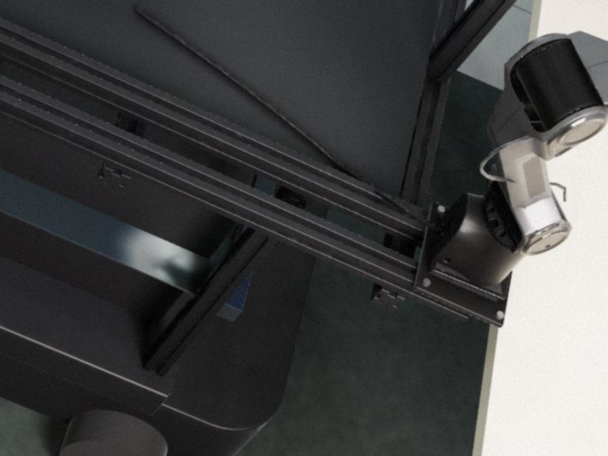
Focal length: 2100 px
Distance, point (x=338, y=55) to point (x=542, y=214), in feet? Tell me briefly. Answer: The distance is about 1.3 ft.
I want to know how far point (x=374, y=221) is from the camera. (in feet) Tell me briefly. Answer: Looks like 7.8 ft.
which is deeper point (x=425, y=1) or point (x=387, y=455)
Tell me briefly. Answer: Point (x=387, y=455) is the more distant one.
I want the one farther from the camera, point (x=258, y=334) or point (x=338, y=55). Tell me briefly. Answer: That would be point (x=258, y=334).
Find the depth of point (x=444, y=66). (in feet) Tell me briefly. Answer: Close to 8.3 ft.
